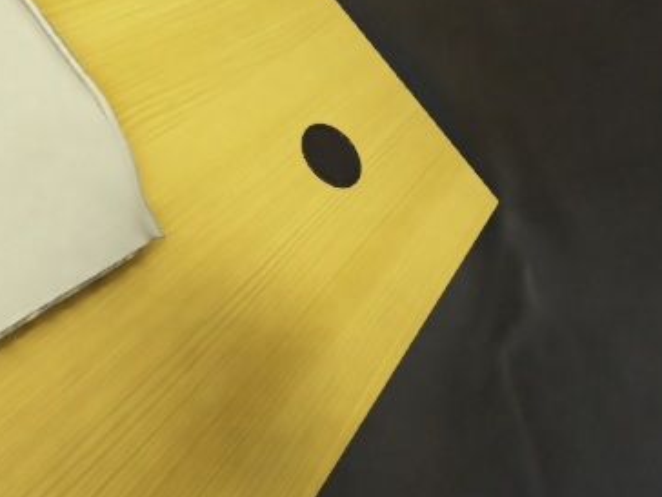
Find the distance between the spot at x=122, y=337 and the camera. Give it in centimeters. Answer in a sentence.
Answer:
Seen from the camera, the spot at x=122, y=337 lies at a depth of 40.3 cm.
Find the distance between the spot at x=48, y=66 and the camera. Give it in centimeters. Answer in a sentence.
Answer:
Seen from the camera, the spot at x=48, y=66 lies at a depth of 43.6 cm.
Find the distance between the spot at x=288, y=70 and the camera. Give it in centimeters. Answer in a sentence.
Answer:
Seen from the camera, the spot at x=288, y=70 lies at a depth of 57.2 cm.
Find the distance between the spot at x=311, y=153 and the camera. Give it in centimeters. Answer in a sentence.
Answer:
Seen from the camera, the spot at x=311, y=153 lies at a depth of 54.7 cm.
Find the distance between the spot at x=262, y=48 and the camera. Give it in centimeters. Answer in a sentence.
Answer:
Seen from the camera, the spot at x=262, y=48 lies at a depth of 56.4 cm.
